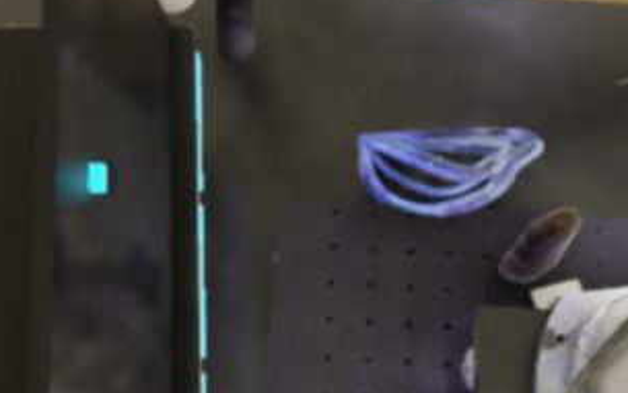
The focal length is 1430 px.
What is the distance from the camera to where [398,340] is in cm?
91.4

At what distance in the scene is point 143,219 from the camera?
0.725 metres

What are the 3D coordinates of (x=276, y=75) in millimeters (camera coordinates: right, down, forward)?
(-26, -85, 1009)

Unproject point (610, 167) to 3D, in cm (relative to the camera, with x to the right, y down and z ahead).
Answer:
(20.7, -2.0, 98.9)

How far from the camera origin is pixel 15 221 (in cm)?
78.9

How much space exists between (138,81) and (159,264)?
0.313 feet

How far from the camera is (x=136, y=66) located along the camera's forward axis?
0.746m

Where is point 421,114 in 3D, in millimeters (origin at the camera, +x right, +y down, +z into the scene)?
(75, -58, 1000)

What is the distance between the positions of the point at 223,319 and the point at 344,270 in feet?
0.276

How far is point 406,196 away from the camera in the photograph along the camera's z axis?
3.190 ft

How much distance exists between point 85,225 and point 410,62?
45.0cm

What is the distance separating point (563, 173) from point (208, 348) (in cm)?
27.2

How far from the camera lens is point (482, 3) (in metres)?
1.043

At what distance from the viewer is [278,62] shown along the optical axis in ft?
3.324

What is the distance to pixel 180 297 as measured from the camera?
77.3 centimetres

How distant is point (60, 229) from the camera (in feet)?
1.890

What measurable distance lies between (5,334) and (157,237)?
0.307ft

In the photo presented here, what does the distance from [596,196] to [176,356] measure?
355 mm
